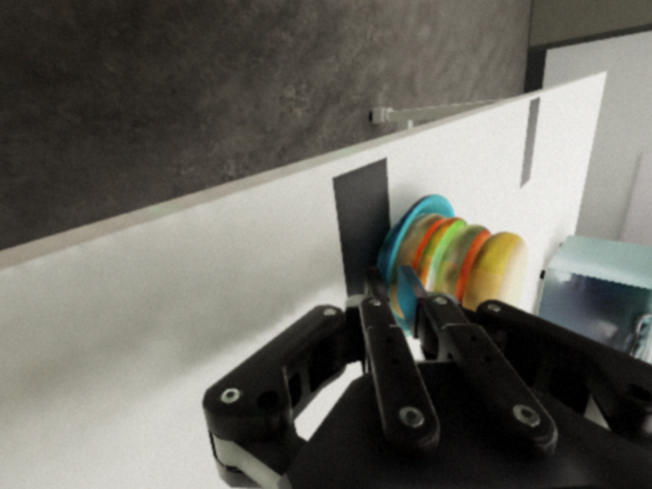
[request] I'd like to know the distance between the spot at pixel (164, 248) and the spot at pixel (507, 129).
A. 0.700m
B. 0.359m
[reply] B
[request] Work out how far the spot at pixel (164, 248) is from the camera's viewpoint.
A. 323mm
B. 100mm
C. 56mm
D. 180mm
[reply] B
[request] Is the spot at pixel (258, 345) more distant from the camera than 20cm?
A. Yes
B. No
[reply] B
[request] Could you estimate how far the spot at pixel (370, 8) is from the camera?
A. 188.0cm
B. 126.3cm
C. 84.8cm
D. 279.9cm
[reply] B
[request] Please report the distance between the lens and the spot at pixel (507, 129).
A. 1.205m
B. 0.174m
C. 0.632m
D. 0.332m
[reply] D
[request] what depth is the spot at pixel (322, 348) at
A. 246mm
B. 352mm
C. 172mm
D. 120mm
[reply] D
